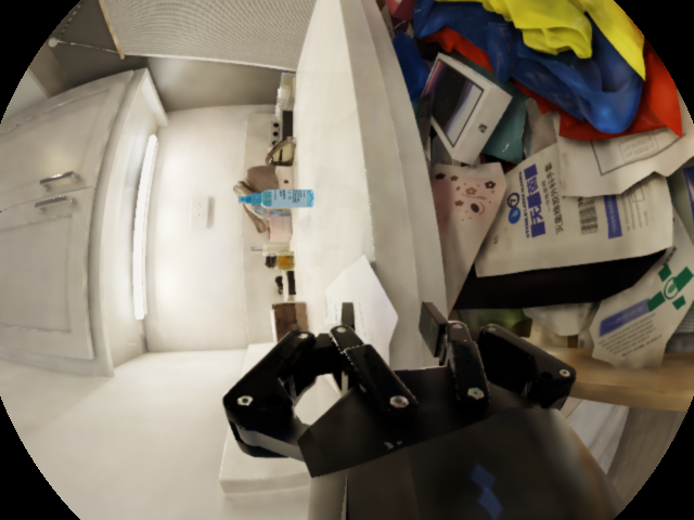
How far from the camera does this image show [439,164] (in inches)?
12.19

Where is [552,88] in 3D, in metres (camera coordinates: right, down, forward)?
(0.173, -0.144, 0.131)

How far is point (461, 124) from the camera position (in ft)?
0.779

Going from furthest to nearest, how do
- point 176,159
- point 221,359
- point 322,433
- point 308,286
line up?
point 176,159 > point 221,359 > point 308,286 > point 322,433

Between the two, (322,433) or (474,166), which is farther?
(474,166)

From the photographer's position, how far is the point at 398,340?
203mm

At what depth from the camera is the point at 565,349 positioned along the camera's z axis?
0.625 feet

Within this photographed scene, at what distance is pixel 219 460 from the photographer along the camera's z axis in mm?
185

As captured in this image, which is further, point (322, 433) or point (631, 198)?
point (631, 198)

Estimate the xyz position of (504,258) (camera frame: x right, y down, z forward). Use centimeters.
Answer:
(16.3, -0.2, 23.1)

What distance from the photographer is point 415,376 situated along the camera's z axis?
9.0 centimetres

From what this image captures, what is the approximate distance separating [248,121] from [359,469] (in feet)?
3.347

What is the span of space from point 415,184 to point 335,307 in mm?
167

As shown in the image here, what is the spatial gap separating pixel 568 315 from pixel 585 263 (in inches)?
2.21

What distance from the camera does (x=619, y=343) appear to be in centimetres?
11.3

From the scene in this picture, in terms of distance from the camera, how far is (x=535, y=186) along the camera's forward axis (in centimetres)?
19.2

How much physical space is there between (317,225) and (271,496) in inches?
14.29
